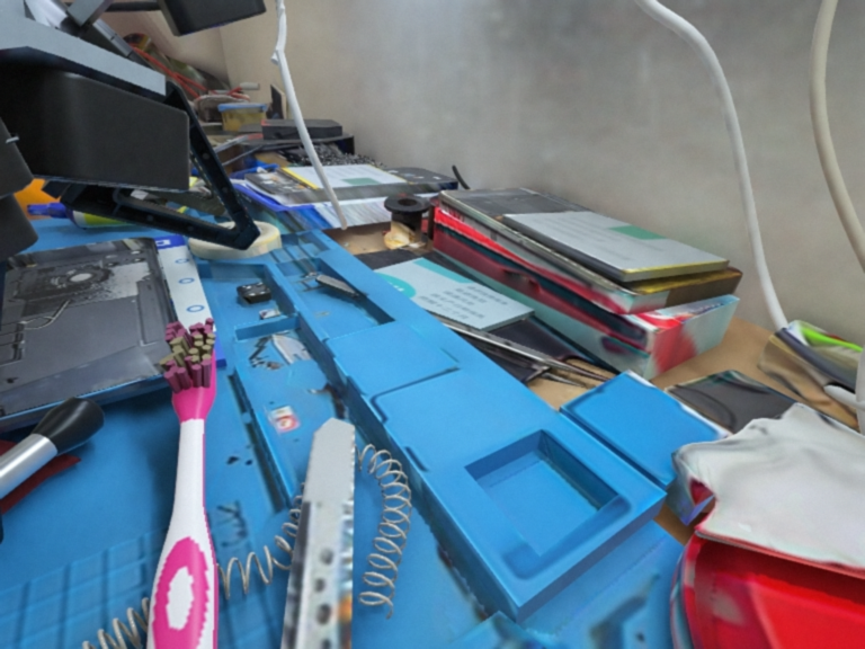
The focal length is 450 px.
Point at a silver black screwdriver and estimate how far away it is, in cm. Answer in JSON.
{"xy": [65, 428], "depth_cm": 13.4}
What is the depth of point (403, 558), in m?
0.117
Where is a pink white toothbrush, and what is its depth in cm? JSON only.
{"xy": [196, 585], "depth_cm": 9.4}
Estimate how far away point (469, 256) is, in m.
0.274
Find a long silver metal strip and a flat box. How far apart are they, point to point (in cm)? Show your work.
Long silver metal strip: pixel (318, 625), depth: about 9.4 cm
Flat box: pixel (694, 334), depth: about 19.3 cm
Offset in the image plane: about 14.9 cm
Depth offset = 19.3 - 9.4 = 9.9 cm
Straight-line distance = sqrt(offset in the image plane^2 + depth offset^2) = sqrt(14.9^2 + 9.9^2) = 17.9 cm
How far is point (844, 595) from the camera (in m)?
0.108
